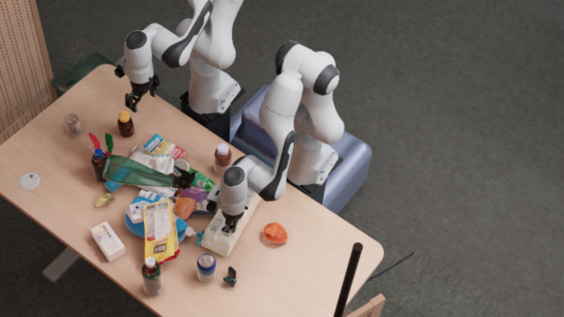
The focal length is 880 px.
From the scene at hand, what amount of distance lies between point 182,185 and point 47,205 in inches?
19.54

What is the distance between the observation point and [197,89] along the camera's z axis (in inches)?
132.25

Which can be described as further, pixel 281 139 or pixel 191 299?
pixel 191 299

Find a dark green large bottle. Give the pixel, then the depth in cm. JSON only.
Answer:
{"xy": [117, 173], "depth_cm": 312.2}

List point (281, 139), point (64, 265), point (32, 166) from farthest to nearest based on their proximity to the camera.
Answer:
point (64, 265), point (32, 166), point (281, 139)

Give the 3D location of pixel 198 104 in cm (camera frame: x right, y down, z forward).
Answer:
(-32.6, -21.1, 341.8)

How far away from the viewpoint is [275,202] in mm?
3238

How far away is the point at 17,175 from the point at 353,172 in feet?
4.591

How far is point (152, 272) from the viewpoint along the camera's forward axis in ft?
9.372

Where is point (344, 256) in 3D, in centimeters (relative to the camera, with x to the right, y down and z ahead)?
(22.2, 35.0, 312.6)

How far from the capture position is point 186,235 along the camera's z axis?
3084 mm

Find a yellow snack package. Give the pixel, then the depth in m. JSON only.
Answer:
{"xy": [161, 238], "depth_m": 3.013}

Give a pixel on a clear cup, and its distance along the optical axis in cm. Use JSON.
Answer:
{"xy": [73, 129], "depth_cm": 331.8}

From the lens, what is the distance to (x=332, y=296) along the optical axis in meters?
3.033

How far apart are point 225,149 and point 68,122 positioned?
627 millimetres

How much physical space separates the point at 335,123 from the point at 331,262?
0.505 m

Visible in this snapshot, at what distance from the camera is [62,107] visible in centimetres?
342.6

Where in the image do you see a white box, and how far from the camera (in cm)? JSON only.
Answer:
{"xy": [107, 243], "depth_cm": 304.3}

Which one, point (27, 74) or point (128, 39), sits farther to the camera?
point (27, 74)

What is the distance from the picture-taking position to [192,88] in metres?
3.381

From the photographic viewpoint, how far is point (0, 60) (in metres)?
3.672
